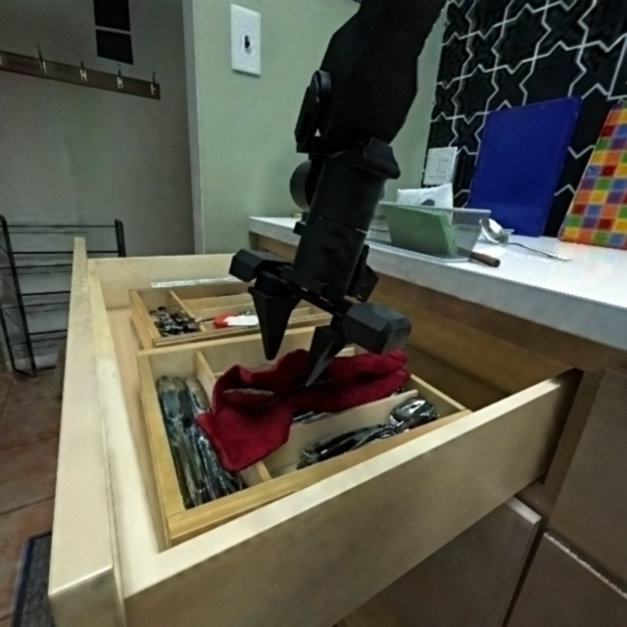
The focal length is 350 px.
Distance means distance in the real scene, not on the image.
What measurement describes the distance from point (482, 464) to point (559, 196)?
33.79 inches

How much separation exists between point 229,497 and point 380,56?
1.061ft

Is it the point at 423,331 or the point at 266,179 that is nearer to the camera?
the point at 423,331

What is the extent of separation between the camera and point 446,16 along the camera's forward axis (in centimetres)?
107.5

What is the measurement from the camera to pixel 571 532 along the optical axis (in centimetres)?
35.7

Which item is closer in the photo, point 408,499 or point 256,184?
point 408,499

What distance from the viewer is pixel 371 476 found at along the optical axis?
0.716ft

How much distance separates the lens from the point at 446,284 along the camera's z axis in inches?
16.98

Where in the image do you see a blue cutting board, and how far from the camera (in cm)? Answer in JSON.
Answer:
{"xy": [514, 203], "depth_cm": 91.3}

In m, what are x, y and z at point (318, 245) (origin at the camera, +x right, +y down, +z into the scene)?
(0.005, -0.058, 0.297)

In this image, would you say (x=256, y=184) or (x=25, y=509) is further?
(x=25, y=509)

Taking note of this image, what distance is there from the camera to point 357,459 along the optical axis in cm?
29.9

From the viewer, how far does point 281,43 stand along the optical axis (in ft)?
2.786

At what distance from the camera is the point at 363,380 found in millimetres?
451

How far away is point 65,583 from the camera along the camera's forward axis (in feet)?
0.363

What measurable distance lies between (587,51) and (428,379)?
0.861 meters

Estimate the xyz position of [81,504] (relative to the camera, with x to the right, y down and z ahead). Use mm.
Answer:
(-92, 76, 138)

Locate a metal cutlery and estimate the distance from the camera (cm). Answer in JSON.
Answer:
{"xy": [200, 393], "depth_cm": 43.8}

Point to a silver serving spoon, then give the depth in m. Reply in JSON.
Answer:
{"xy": [498, 237], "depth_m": 0.694}

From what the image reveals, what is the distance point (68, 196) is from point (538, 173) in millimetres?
2001
